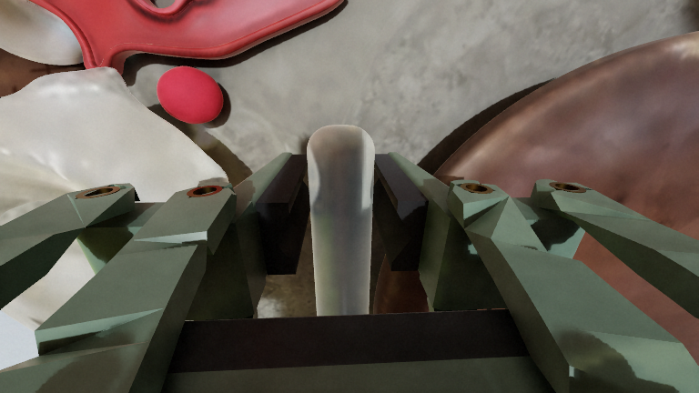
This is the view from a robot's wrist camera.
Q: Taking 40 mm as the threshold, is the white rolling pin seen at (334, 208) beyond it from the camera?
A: Yep.
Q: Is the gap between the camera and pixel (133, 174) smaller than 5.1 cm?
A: Nope.
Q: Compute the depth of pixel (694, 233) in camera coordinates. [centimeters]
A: About 11.2 cm from the camera.
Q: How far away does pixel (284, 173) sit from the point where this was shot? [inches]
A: It's roughly 2.9 in from the lens.
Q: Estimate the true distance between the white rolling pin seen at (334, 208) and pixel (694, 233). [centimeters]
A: It comes to 17.3 cm.
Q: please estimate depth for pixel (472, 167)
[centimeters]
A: About 9.4 cm from the camera.
